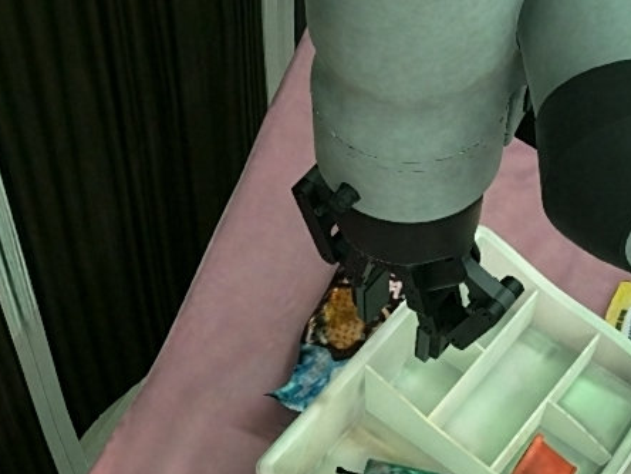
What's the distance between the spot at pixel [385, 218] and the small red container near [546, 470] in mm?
230 millimeters.
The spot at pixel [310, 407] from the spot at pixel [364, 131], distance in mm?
231 millimeters.
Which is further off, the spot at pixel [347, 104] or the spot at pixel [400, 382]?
The spot at pixel [400, 382].
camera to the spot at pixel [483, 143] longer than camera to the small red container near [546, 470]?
No.
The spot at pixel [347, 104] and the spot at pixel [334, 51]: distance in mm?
34 millimeters.
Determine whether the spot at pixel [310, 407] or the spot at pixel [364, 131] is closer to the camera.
The spot at pixel [364, 131].
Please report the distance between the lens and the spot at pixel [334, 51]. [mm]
523 millimeters.
